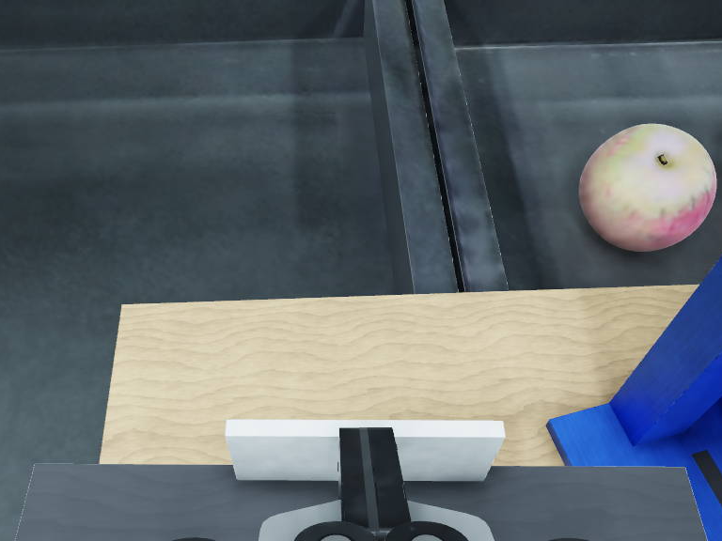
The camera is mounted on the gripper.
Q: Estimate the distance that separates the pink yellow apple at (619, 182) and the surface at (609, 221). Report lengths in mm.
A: 27 millimetres or so.
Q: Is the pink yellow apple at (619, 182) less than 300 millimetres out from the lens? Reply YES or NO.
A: NO
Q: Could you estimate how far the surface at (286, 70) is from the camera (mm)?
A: Looks like 609 millimetres.
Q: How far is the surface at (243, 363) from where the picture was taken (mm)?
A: Looks like 347 millimetres.
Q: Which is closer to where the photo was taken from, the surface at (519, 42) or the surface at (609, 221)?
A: The closer one is the surface at (609, 221).
